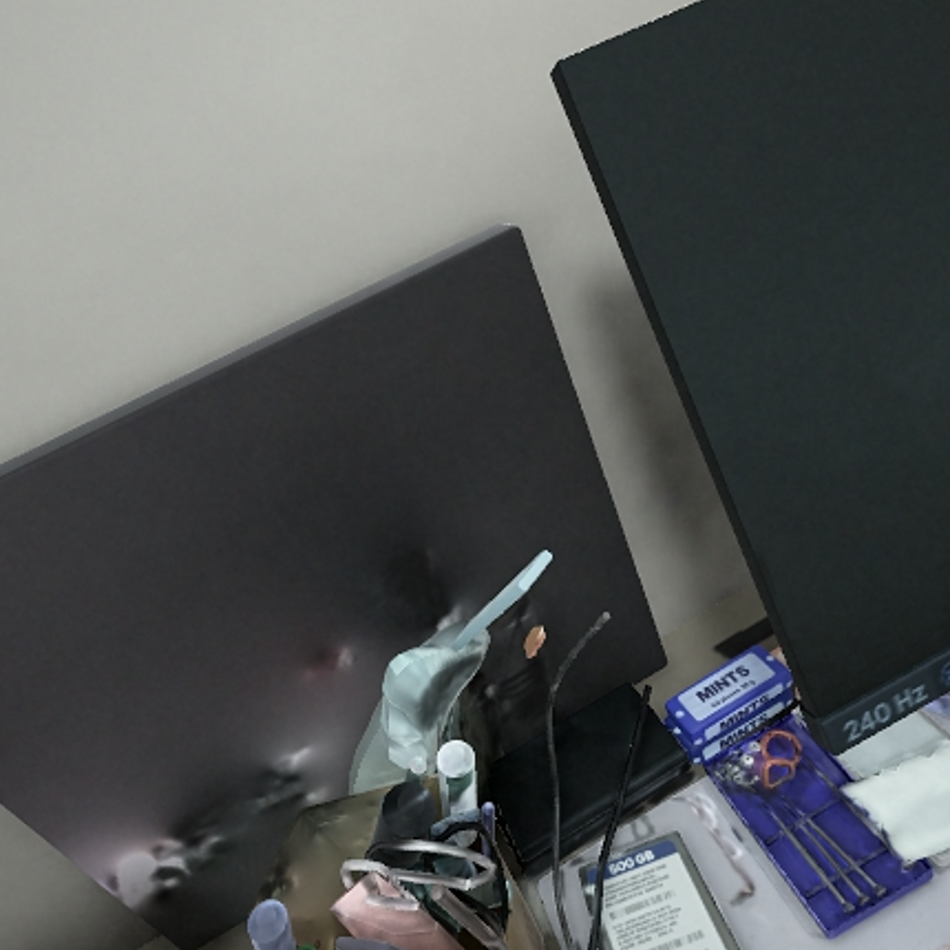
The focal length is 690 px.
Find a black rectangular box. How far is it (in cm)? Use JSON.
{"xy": [599, 723], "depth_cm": 51.8}
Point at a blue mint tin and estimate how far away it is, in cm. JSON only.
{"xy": [734, 685], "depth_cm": 49.2}
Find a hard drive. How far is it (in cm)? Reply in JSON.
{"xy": [644, 906], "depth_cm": 41.9}
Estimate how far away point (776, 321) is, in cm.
29.6
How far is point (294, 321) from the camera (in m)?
0.40
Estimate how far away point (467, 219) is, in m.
0.41
